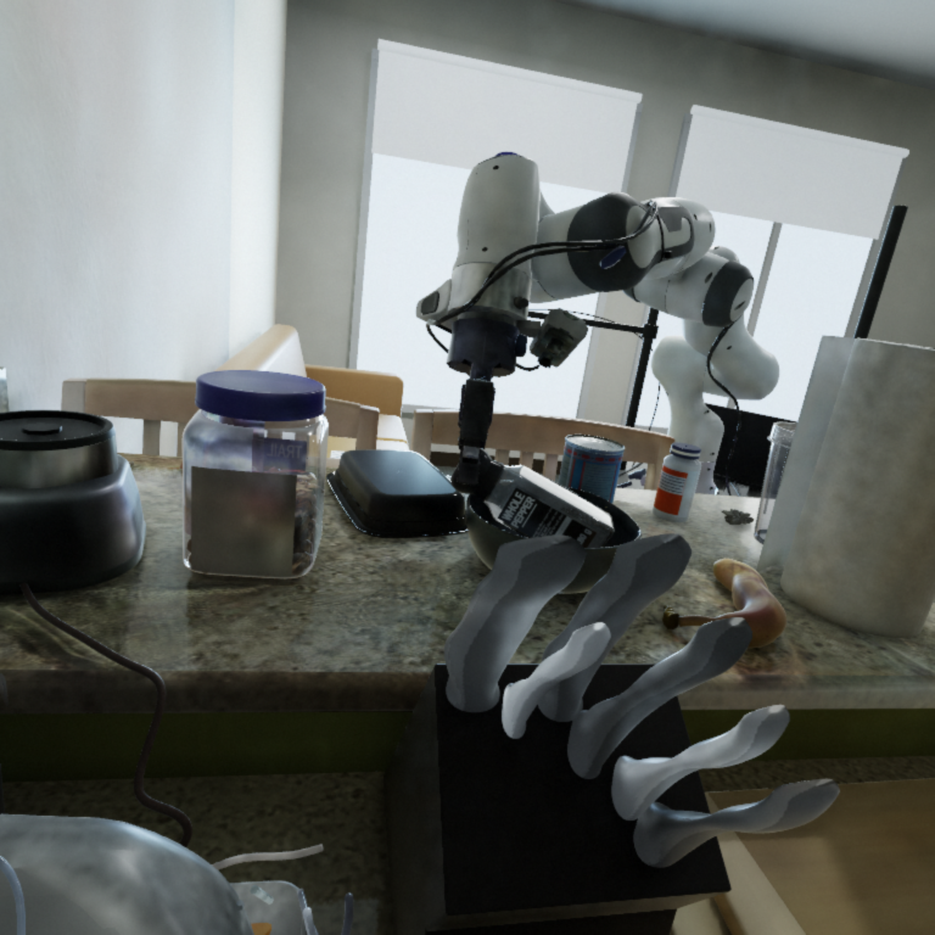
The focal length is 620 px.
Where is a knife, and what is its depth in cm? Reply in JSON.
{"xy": [632, 779], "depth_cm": 26.0}
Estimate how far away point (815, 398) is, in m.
0.686
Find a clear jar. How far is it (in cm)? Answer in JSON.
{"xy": [262, 490], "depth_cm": 54.2}
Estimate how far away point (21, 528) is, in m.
0.491
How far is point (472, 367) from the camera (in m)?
0.638
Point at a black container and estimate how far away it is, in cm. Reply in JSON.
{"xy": [386, 497], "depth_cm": 70.3}
